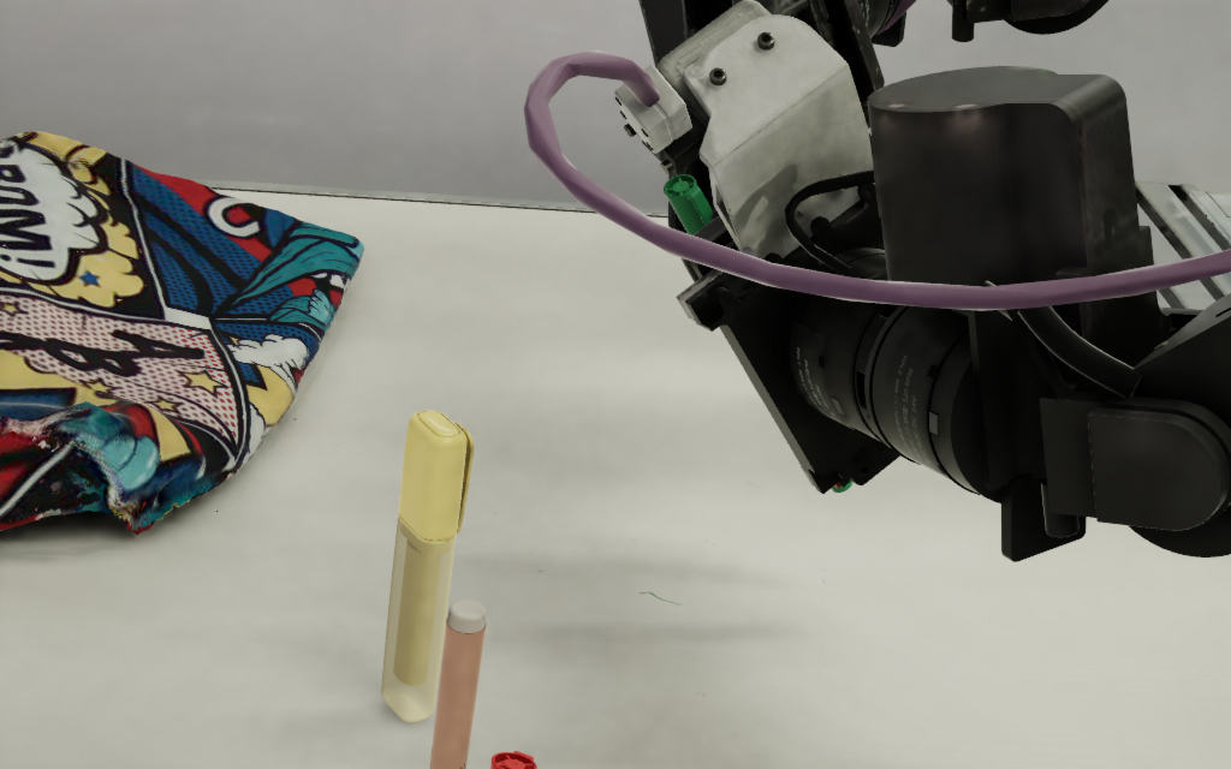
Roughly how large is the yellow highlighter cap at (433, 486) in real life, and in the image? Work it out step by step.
Physical size ≈ 4.3 cm
Edges: (426, 538), (444, 414)
Apparent size = √((444 - 426)² + (538 - 414)²) = 125 px
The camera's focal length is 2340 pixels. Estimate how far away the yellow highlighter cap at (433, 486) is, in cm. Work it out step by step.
Depth = focal length · physical size / apparent size = 2340 · 4.3 / 125 = 80.5 cm
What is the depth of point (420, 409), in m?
1.04
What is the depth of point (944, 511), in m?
1.02
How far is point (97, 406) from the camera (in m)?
0.90
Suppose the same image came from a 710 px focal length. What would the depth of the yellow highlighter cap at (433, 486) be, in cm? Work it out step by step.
Depth = focal length · physical size / apparent size = 710 · 4.3 / 125 = 24.4 cm
